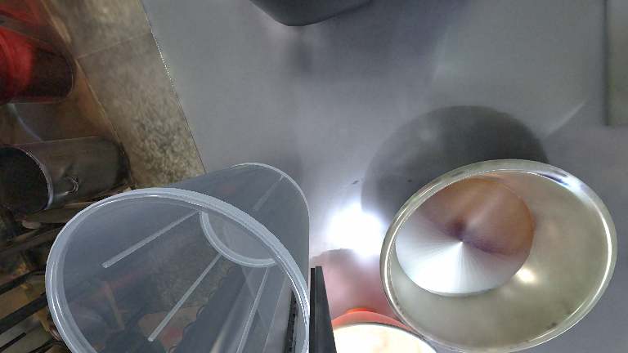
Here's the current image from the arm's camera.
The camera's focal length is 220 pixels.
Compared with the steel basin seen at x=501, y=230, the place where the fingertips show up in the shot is lower.
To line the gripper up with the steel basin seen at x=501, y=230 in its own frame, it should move 24.7 cm right and 3.0 cm down.
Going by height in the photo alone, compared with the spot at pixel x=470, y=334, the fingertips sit higher.
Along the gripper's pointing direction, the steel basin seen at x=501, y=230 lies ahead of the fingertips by 13.2 cm.
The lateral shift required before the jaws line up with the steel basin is 24.7 cm right.
